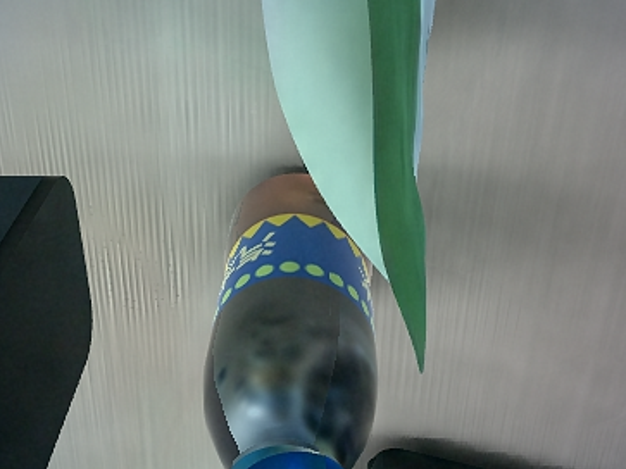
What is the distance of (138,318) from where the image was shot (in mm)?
367

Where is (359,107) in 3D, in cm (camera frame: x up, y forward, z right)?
(2.1, 13.7, 0.8)

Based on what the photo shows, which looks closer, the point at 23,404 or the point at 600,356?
the point at 23,404

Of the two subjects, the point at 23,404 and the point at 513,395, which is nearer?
the point at 23,404

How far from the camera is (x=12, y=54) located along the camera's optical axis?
0.307m

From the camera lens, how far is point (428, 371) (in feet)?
1.257

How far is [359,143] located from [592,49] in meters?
0.199

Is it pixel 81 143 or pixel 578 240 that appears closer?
pixel 81 143

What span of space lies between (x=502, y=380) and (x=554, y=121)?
128 millimetres

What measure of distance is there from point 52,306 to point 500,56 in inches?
10.22

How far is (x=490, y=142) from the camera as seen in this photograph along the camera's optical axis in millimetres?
326

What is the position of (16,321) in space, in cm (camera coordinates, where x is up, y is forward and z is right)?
(-0.7, 6.9, -2.5)

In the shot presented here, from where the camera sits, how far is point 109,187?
33.5cm

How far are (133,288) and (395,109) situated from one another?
9.89 inches

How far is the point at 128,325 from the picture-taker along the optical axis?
369 millimetres

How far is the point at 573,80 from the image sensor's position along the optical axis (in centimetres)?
31.4

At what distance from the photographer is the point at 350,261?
282 millimetres
